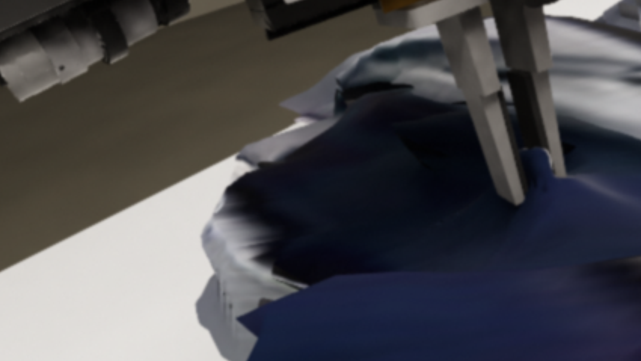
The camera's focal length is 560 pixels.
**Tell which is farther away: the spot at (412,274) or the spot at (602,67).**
The spot at (602,67).

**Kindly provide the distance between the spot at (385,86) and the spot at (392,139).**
3.1 inches.

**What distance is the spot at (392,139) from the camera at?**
13.6 inches.

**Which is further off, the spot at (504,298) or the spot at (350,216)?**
The spot at (350,216).

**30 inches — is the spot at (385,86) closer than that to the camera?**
Yes.

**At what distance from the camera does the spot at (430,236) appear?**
9.4 inches.

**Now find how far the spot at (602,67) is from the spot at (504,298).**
9.7 inches.

